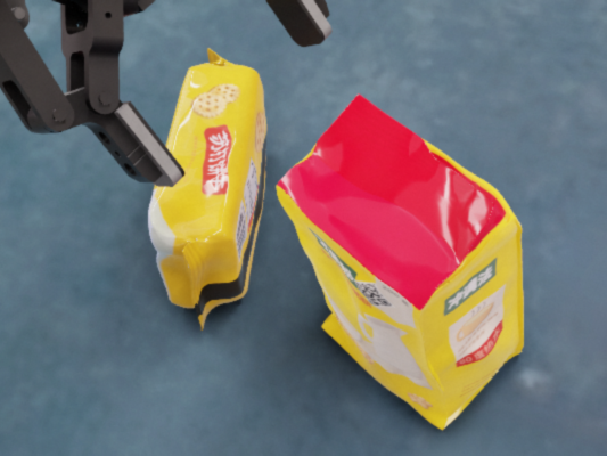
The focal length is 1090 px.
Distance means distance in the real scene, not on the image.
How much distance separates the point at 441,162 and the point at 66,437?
276 mm

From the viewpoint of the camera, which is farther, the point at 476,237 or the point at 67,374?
the point at 67,374

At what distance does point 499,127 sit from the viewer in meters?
0.735

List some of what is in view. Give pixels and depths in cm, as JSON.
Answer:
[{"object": "yellow biscuit pack", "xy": [218, 99], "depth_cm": 64.8}]

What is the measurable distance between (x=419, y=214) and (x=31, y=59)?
0.194 meters

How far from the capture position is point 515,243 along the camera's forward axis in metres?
0.524

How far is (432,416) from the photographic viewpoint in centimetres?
60.8

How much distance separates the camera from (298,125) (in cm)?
75.2

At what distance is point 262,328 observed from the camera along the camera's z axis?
0.662 meters

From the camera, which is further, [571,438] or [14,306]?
[14,306]

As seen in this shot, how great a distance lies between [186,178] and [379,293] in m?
0.162

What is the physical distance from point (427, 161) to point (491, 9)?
32.7cm

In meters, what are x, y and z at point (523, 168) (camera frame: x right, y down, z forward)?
(0.143, -0.039, 0.713)

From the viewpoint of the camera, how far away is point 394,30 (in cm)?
79.7

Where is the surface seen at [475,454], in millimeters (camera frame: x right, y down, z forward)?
(95, 124, 603)

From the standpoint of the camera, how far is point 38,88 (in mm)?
395

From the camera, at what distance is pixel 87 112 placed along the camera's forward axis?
16.17 inches
